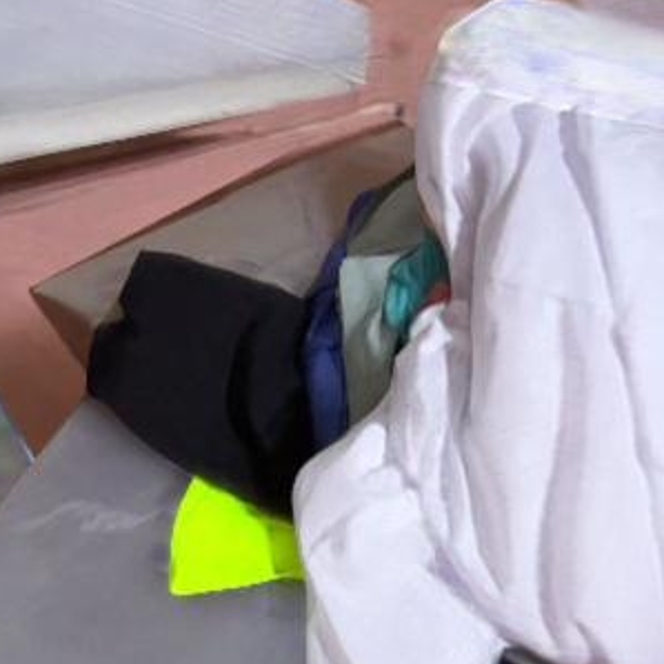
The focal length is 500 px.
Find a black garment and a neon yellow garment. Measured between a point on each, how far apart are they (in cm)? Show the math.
Black garment: pixel (203, 336), depth ≈ 40.0 cm
Neon yellow garment: pixel (205, 534), depth ≈ 32.0 cm
Gap in the image plane ≈ 12.3 cm
Depth gap = 40.0 - 32.0 = 8.0 cm
Distance = √(gap in the image plane² + depth gap²) = √(12.3² + 8.0²) = 14.7 cm
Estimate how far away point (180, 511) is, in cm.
33.0
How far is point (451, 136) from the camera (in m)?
0.275
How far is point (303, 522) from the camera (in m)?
0.233
